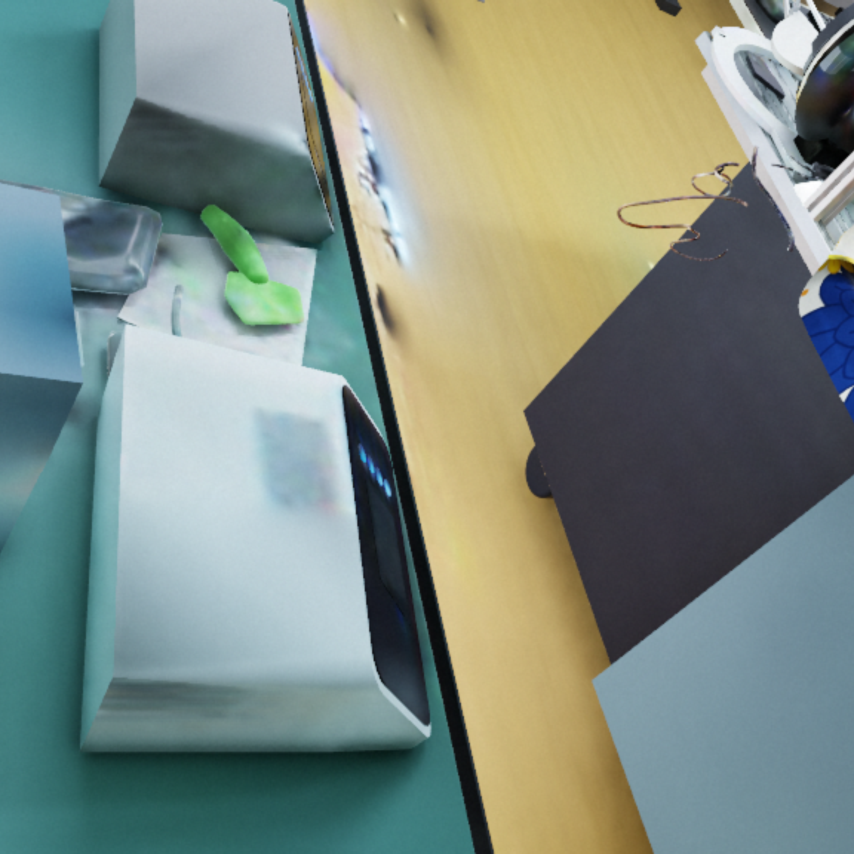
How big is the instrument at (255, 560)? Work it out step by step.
True span ≈ 21.4 cm
Edge pixels: (255, 355), (255, 751)
Span in the image = 751 − 355 = 396 px
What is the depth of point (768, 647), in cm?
140.7
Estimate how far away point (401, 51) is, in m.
2.668
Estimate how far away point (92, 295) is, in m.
0.723
